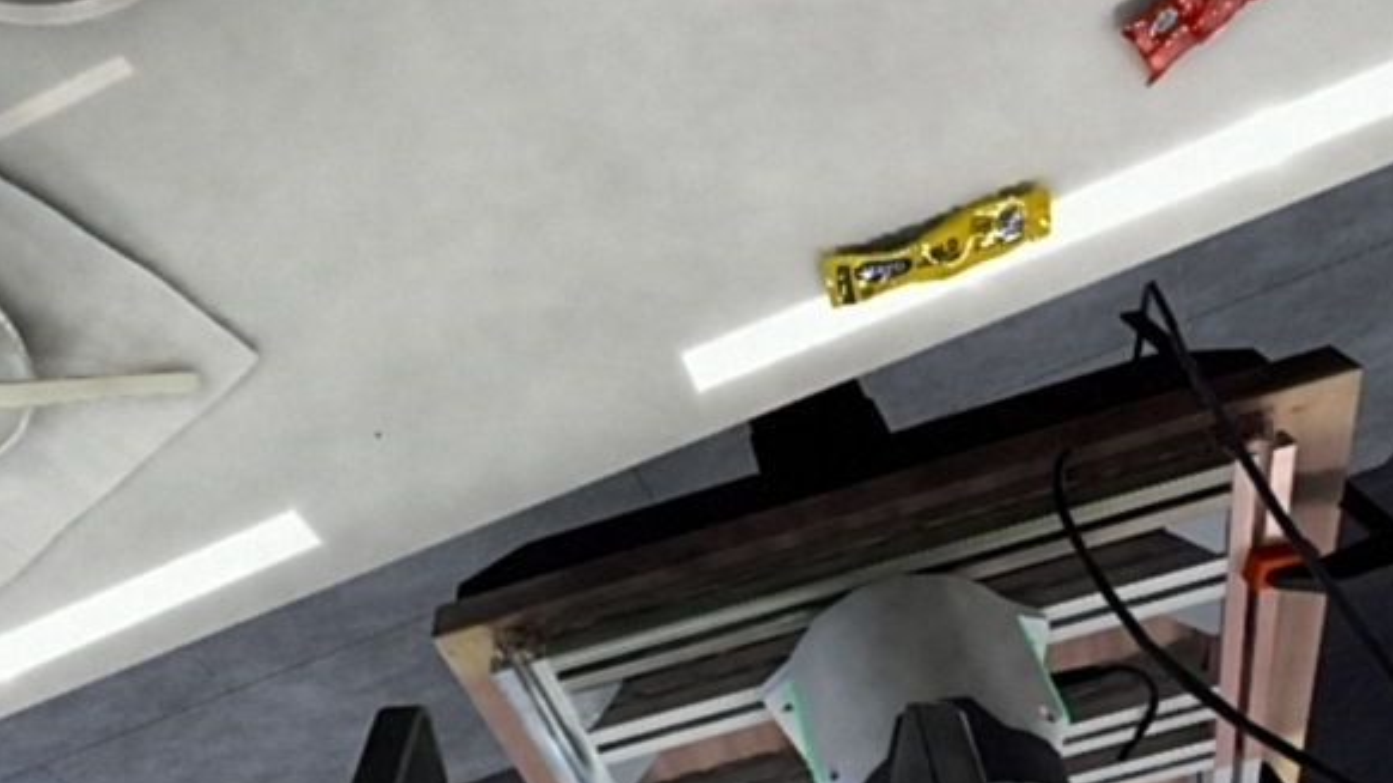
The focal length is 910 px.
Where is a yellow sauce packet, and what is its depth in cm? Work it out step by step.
Position in the image: (970, 231)
Opposite edges: (828, 291), (1050, 205)
Span in the image = √((1050 − 828)² + (291 − 205)²) = 238 px
True span ≈ 10.8 cm
Distance from the camera = focal length × true span / span in the image = 910 × 10.8 / 238 = 41.3 cm
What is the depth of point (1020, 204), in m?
0.415
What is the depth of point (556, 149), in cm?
38.9
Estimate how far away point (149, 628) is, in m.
0.520
